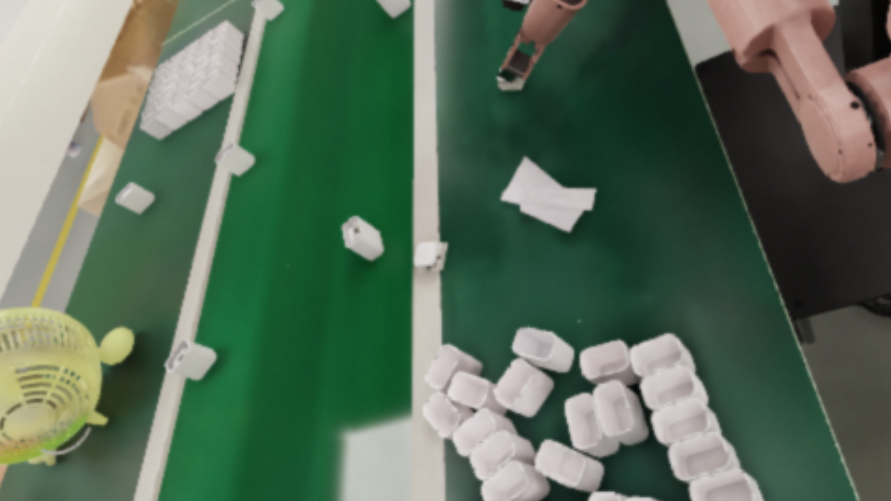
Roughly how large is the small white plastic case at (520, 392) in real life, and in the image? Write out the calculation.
True span ≈ 4.3 cm
Edge pixels: (509, 409), (536, 369)
Span in the image = sqrt((536 - 509)^2 + (409 - 369)^2) = 48 px
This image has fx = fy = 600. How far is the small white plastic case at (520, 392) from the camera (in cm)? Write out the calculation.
Depth = focal length * true span / span in the image = 600 * 4.3 / 48 = 53.8 cm
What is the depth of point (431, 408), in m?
0.594
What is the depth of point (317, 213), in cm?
90.8
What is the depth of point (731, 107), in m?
1.141
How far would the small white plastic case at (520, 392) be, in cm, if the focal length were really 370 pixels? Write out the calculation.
Depth = focal length * true span / span in the image = 370 * 4.3 / 48 = 33.1 cm
